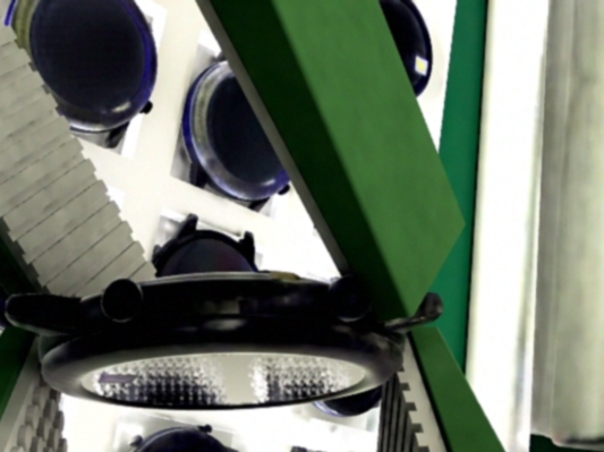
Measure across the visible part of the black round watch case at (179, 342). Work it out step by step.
True span ≈ 4.7 cm
Endpoints: (38, 349), (405, 332)
Span in the image = √((405 - 38)² + (349 - 332)²) = 367 px
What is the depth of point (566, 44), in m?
0.509
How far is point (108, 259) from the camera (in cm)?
13.9
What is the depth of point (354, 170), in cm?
9.0
